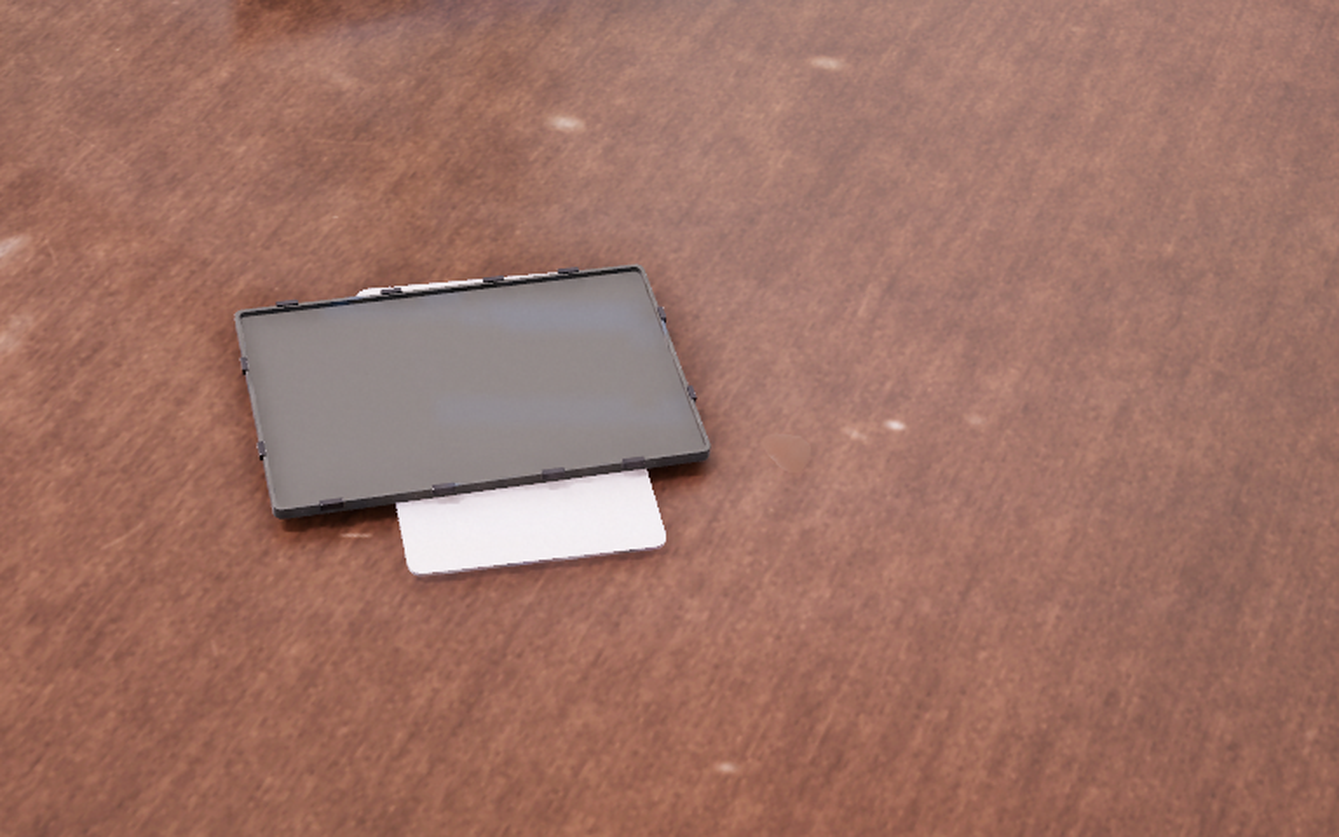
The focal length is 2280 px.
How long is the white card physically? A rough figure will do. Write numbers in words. Six centimetres.
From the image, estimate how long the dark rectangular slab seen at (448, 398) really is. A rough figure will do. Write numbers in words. Ten centimetres.
